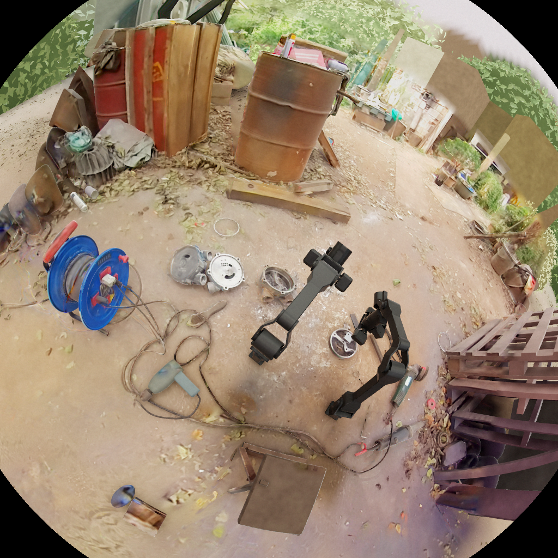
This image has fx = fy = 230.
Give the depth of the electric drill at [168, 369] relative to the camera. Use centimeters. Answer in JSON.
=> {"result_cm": 73.0}
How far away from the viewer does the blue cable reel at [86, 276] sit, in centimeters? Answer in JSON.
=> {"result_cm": 53.0}
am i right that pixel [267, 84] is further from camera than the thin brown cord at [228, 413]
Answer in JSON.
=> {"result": true}
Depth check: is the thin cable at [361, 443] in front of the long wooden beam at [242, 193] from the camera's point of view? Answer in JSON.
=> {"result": true}
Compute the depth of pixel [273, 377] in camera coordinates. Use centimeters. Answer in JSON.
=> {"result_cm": 88.4}
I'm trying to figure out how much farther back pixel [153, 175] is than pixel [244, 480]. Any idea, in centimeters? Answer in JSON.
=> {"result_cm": 71.7}
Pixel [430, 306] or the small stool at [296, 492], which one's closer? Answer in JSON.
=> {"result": "small stool at [296, 492]"}
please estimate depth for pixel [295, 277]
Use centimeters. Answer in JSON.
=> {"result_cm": 118.6}
